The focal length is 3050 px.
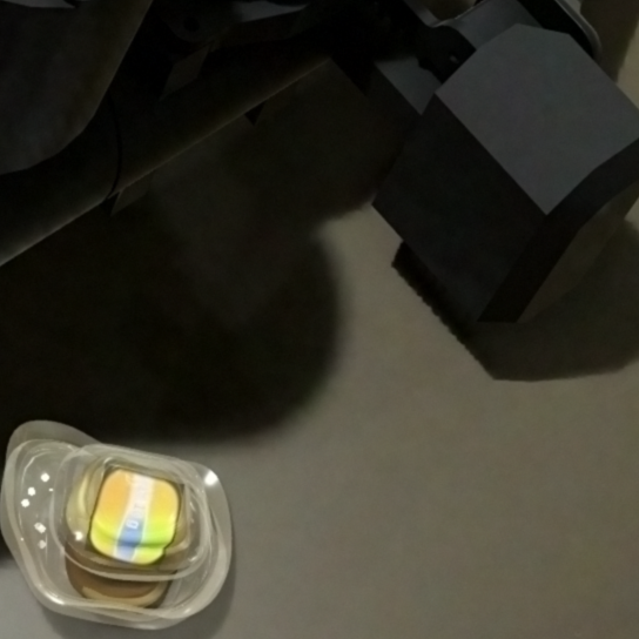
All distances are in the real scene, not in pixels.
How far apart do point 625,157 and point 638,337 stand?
7.5cm

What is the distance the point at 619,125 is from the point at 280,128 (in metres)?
0.10

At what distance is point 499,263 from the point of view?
0.61m

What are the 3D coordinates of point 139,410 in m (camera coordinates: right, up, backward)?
(-0.038, -0.019, -0.647)

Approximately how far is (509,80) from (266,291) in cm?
9.0

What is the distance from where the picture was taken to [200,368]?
2.137 ft

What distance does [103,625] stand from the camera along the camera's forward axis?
2.074ft

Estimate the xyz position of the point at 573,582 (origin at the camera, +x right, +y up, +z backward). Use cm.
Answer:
(5.4, -5.5, -64.1)

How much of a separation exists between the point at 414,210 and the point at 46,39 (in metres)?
0.14

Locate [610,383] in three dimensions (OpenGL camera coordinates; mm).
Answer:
(63, -14, -656)

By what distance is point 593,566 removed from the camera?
0.64m

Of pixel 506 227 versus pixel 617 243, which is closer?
pixel 506 227

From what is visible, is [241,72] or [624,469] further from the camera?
[624,469]

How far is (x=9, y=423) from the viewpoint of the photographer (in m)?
0.65

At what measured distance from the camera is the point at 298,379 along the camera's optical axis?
0.65 metres

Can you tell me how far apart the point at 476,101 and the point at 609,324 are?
0.08 m

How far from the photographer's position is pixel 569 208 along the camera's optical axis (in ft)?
1.94

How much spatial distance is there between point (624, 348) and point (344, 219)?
0.07m

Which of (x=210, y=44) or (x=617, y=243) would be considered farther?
(x=617, y=243)

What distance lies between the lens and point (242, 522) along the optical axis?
0.64 m

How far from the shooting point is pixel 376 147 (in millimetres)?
670
